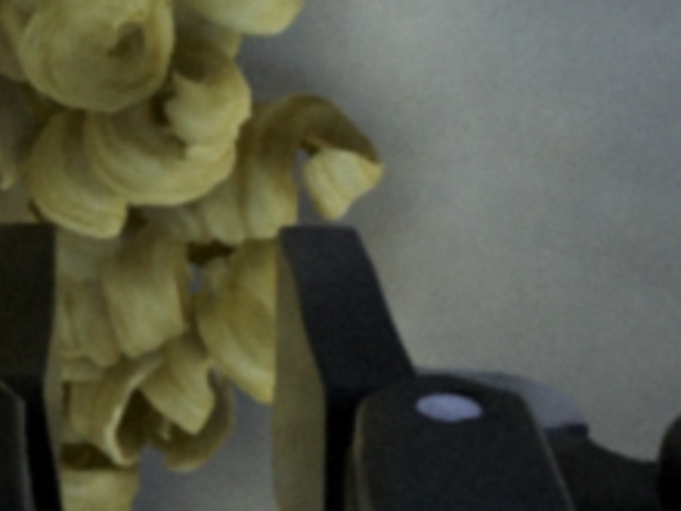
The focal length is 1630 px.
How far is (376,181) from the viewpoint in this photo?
19.0 centimetres

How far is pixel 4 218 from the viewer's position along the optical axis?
0.659ft

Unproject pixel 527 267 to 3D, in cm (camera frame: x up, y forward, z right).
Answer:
(-0.1, 18.8, 2.1)

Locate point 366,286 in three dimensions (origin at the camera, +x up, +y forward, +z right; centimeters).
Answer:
(-0.3, 13.9, 0.2)

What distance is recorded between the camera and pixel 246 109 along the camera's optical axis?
7.02 inches

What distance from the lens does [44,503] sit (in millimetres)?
118

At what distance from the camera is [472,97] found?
184mm

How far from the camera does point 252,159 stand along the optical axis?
19.2 cm

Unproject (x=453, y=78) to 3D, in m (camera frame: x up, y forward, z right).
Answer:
(0.020, 0.184, 0.012)

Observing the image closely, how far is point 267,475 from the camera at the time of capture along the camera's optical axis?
0.217 metres

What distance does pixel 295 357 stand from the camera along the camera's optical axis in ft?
0.457

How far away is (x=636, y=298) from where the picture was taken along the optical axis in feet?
0.586
